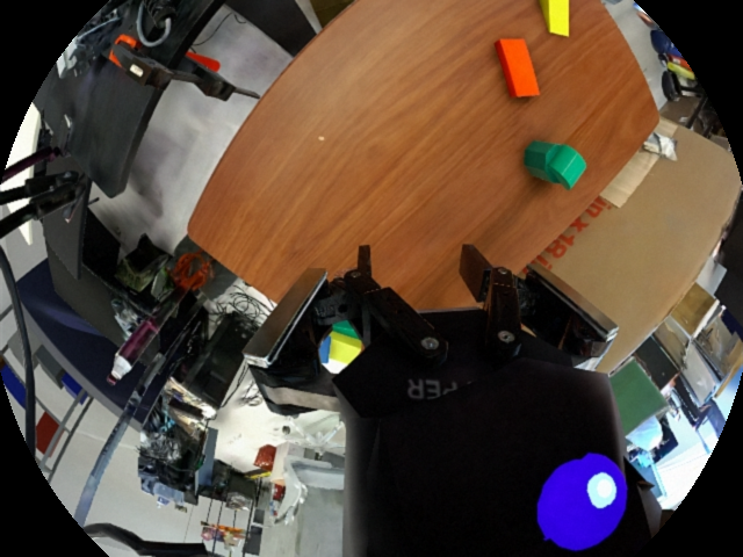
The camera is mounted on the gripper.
| L/R of the red block near x=527, y=86 w.r.t. gripper | Right |
| which closer to hand, the spot at pixel x=562, y=273 or the spot at pixel x=655, y=187 | The spot at pixel x=562, y=273 |
| in-plane offset from the gripper axis to the spot at pixel x=528, y=121 | 132 mm right and 111 mm up |
| forward gripper travel left to the red block near x=527, y=86 | 79 mm |
